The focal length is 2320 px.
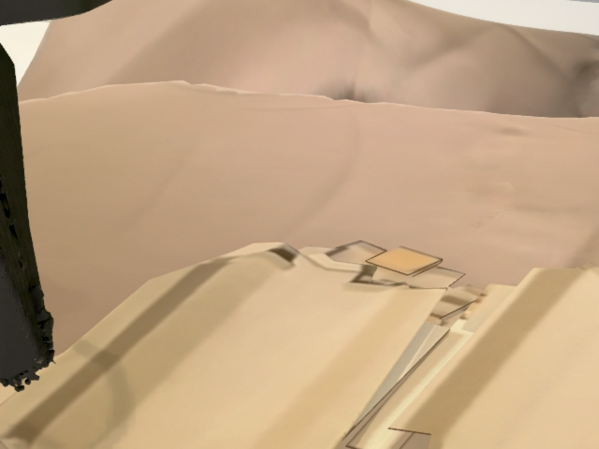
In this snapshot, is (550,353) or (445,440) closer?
(445,440)

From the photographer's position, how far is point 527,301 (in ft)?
2.43

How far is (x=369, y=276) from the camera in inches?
30.53

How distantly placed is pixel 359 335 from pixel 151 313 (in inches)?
2.64

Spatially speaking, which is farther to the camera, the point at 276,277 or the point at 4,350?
the point at 276,277

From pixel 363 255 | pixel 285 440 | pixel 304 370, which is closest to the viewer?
pixel 285 440

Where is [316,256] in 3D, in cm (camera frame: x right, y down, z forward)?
(0.6, 1.1, 78.7)

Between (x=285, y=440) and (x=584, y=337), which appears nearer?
(x=285, y=440)

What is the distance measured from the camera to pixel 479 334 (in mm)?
718

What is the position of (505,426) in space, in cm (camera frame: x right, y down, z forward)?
(6.0, 5.8, 67.1)

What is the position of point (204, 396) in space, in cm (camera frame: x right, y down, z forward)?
(-2.8, 5.1, 68.9)

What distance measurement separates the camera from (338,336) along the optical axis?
0.72 m

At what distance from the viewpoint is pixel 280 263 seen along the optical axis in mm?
774

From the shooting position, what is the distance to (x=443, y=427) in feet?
2.15

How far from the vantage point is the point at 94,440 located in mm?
661

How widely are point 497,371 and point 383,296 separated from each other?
71 mm

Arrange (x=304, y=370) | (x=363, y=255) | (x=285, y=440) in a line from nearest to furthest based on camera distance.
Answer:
(x=285, y=440)
(x=304, y=370)
(x=363, y=255)

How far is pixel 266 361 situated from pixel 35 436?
9.0cm

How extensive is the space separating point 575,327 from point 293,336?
0.09 meters

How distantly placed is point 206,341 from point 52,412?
74 millimetres

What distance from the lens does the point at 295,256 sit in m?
0.78

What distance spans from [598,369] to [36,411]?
0.572ft

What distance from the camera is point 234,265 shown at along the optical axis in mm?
768
